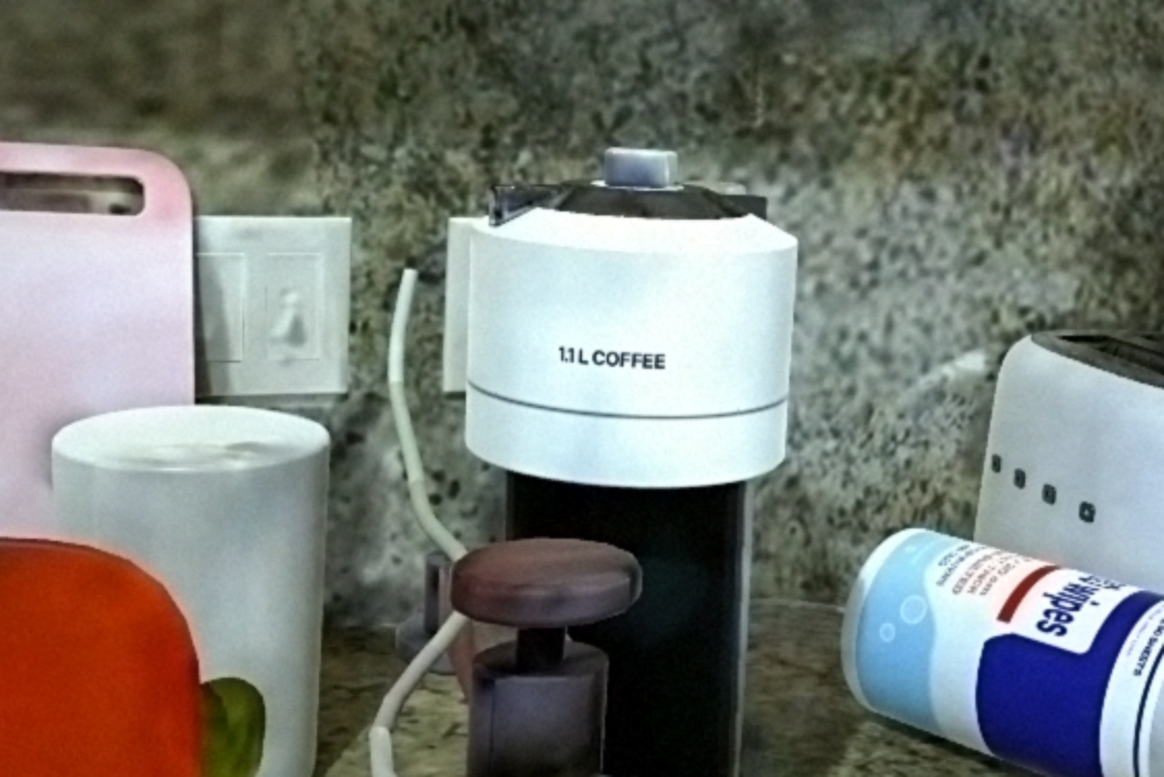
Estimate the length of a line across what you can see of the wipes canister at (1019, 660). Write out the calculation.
Actual span ~ 10.4 cm
Edges: (993, 755), (1047, 563)
Span in pixels = sqrt((1047 - 993)**2 + (755 - 563)**2) = 199 px
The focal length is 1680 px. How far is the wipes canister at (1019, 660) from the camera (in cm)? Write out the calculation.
Distance from the camera = focal length * actual span / span in pixels = 1680 * 10.4 / 199 = 87.8 cm
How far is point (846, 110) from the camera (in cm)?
114.6
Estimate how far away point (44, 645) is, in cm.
65.0
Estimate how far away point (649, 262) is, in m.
0.650
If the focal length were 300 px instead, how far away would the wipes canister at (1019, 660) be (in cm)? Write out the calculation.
Distance from the camera = focal length * actual span / span in pixels = 300 * 10.4 / 199 = 15.7 cm
